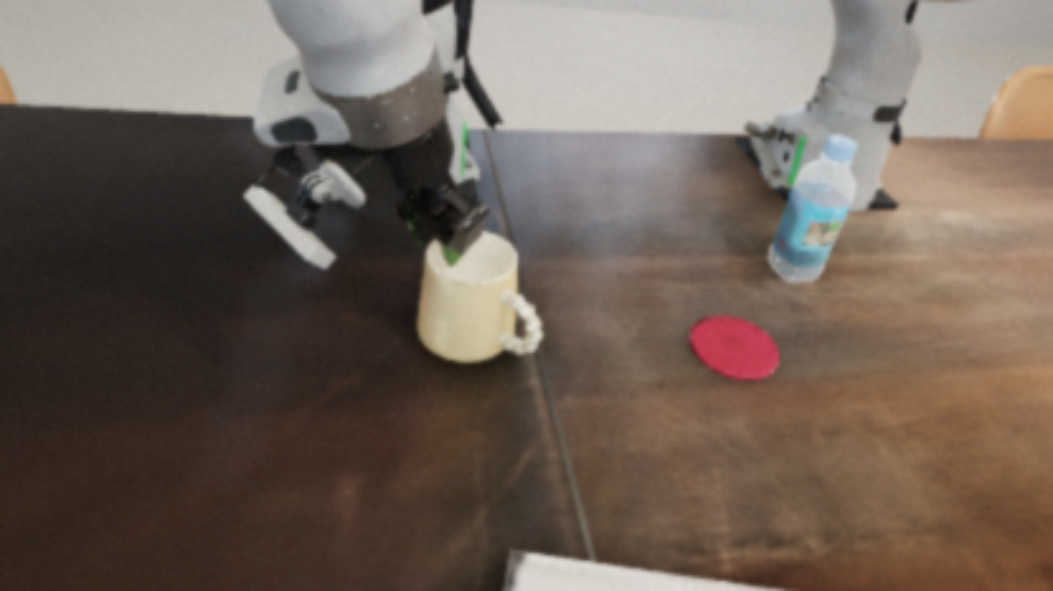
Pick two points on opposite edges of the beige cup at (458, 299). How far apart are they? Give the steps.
Physical span ≈ 8.9 cm
Edges: (419, 306), (517, 290)
Span in pixels = √((517 - 419)² + (306 - 290)²) = 99 px
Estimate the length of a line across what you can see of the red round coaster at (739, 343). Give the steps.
Physical span ≈ 9.1 cm
Edges: (692, 327), (776, 368)
Span in pixels = √((776 - 692)² + (368 - 327)²) = 93 px
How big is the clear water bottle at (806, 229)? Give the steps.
Physical span ≈ 14.7 cm
Edges: (786, 278), (835, 162)
Span in pixels = √((835 - 786)² + (278 - 162)²) = 126 px
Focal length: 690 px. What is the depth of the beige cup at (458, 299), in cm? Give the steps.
Depth = focal length × physical span / span in pixels = 690 × 8.9 / 99 = 62.0 cm
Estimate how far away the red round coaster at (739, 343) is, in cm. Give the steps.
Depth = focal length × physical span / span in pixels = 690 × 9.1 / 93 = 67.5 cm
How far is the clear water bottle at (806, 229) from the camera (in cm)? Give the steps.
Depth = focal length × physical span / span in pixels = 690 × 14.7 / 126 = 80.5 cm
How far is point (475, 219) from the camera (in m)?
0.536
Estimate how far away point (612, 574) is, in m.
0.446
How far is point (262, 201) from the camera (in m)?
0.483
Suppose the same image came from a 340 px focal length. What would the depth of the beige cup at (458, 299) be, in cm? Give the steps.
Depth = focal length × physical span / span in pixels = 340 × 8.9 / 99 = 30.6 cm
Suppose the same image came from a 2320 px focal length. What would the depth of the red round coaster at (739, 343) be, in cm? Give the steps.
Depth = focal length × physical span / span in pixels = 2320 × 9.1 / 93 = 227.0 cm
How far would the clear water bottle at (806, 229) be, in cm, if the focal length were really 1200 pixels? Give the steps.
Depth = focal length × physical span / span in pixels = 1200 × 14.7 / 126 = 140.0 cm
